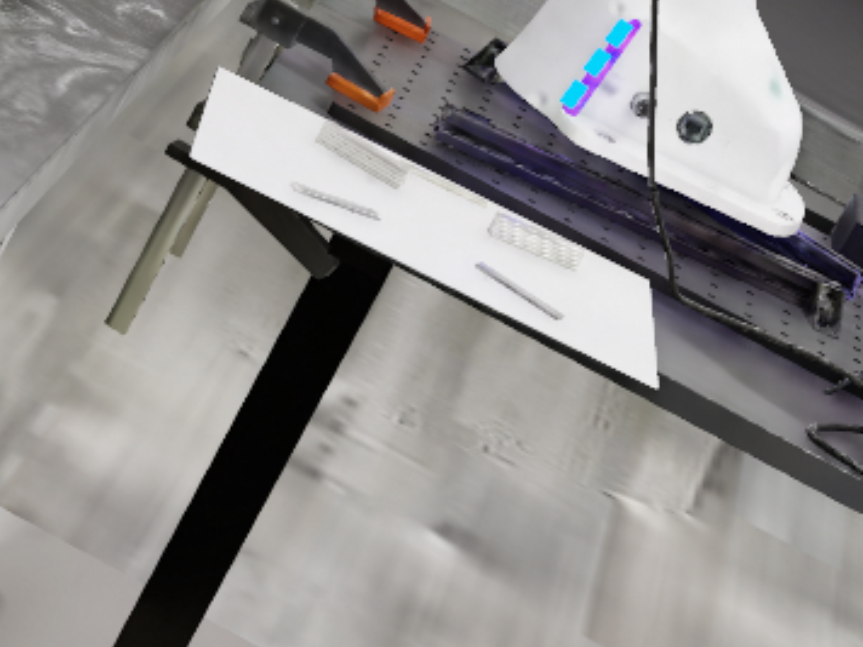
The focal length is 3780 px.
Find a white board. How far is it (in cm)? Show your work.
Location: (430, 216)
Endpoints: (203, 112), (654, 337)
Span in pixels = √((654 - 203)² + (337 - 112)²) = 504 px
Real span ≈ 29.9 cm
Depth = focal length · real span / span in pixels = 3780 · 29.9 / 504 = 224.2 cm
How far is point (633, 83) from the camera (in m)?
2.40
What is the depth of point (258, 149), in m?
2.23
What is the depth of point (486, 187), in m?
2.36
